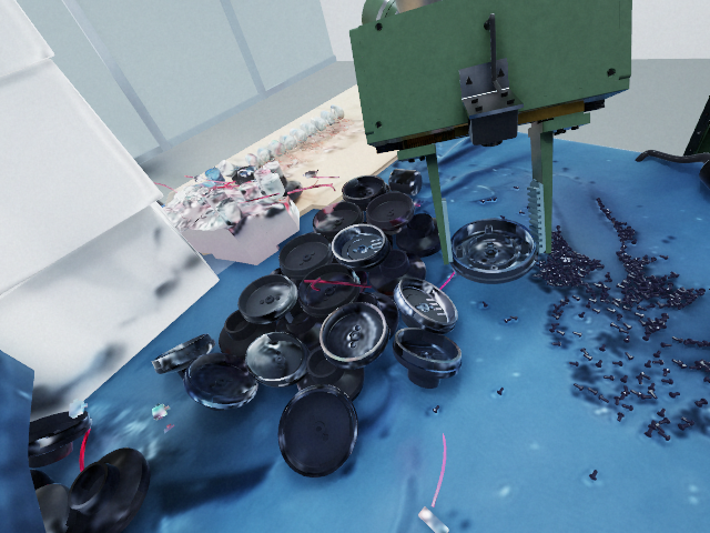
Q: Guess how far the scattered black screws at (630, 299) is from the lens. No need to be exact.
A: 11 inches
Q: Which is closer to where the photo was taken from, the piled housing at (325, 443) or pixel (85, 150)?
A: The piled housing at (325, 443)
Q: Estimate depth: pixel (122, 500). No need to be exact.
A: 10 inches
